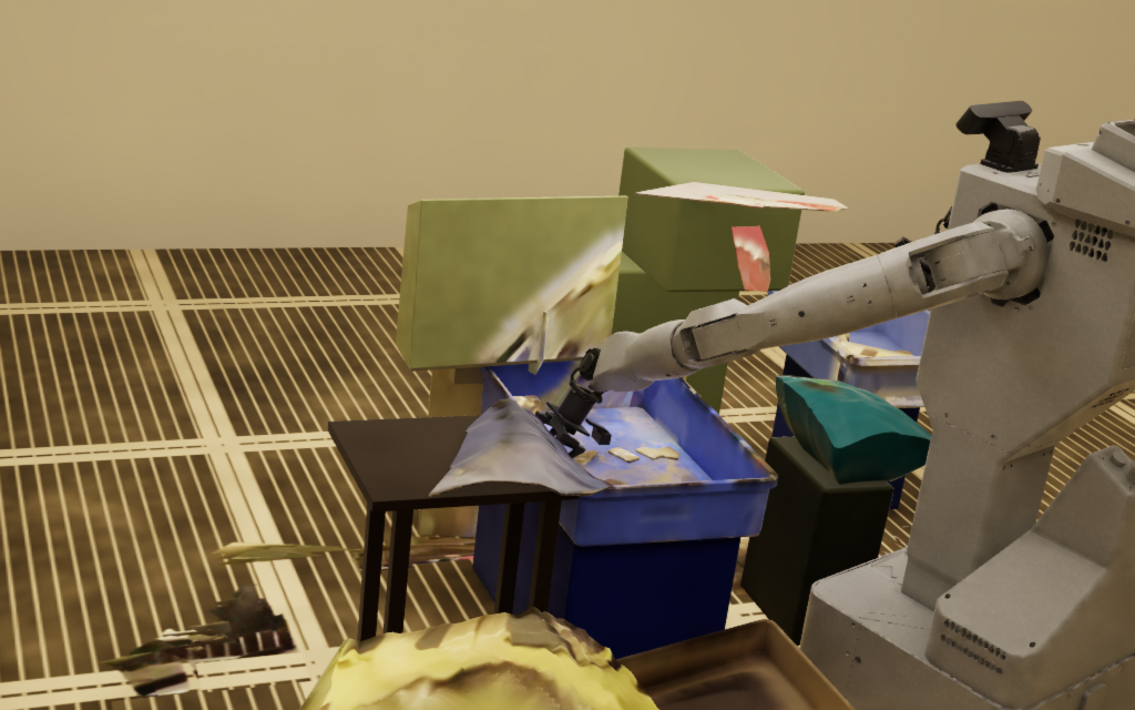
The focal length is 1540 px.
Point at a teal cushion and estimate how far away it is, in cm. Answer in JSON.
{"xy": [873, 430], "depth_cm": 310.0}
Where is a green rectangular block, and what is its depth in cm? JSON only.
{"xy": [489, 249], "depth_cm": 306.8}
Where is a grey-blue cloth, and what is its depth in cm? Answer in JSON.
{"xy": [493, 439], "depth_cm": 282.7}
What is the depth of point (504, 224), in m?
3.063
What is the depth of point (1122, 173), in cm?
249.0
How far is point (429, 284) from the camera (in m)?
3.040
